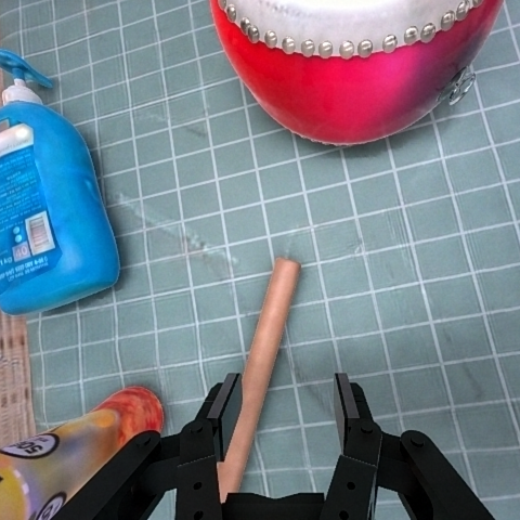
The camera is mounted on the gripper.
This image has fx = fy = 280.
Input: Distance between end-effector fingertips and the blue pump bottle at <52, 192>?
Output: 303 mm
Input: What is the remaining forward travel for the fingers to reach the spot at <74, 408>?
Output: 135 mm
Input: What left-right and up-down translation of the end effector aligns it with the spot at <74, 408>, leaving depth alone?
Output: 243 mm left / 117 mm down
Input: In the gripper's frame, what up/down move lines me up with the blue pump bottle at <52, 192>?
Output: 116 mm up
